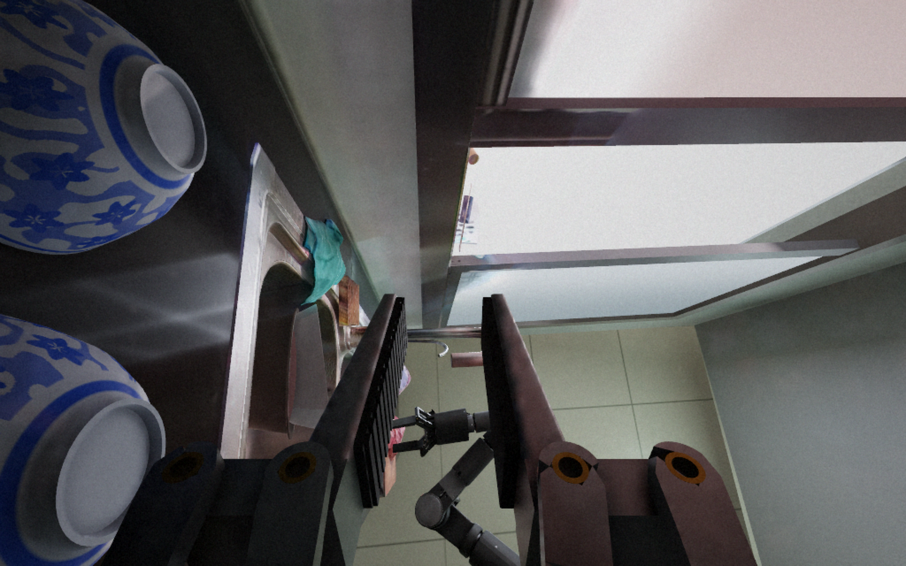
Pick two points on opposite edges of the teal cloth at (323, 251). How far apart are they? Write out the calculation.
Actual span ≈ 13.3 cm
Edges: (322, 295), (325, 218)
Span in pixels = √((325 − 322)² + (295 − 218)²) = 77 px
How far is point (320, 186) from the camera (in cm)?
61.7
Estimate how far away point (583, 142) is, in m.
0.513
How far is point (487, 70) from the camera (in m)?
0.393
